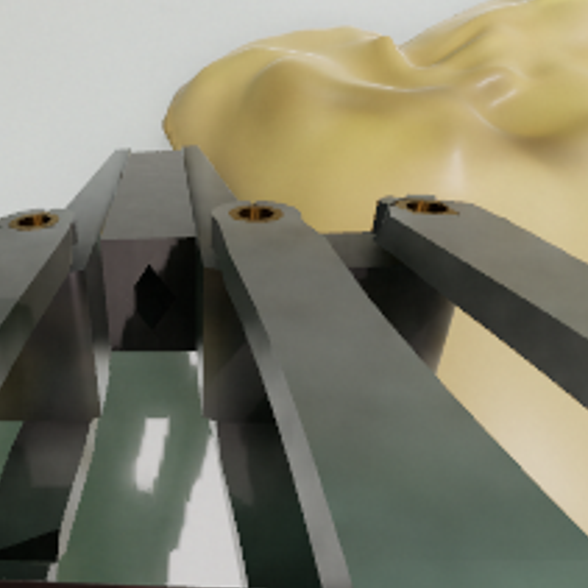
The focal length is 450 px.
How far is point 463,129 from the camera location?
120mm

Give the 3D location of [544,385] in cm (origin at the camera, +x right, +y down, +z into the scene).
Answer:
(4.0, 1.6, 10.9)

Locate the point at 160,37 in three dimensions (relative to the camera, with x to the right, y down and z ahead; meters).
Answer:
(-0.054, -0.098, 0.157)

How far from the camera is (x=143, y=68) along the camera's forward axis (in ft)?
0.494

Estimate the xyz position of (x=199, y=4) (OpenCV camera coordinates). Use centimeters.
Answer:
(-4.1, -11.5, 16.7)

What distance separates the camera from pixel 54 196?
0.411ft

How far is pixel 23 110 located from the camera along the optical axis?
0.133 metres

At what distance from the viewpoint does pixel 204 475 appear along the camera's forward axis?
111 mm

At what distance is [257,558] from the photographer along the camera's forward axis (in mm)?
46

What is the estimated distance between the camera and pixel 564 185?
0.122 meters

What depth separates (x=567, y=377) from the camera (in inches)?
1.46

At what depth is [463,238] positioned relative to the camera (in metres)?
0.049
